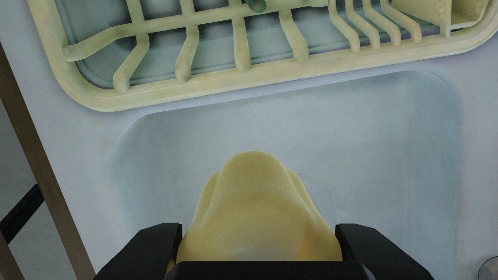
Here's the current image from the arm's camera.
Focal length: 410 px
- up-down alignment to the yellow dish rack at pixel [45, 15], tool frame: Up: 7.0 centimetres
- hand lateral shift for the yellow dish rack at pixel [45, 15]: Left: 8.0 centimetres
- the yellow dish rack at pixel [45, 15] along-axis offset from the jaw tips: 5.2 centimetres
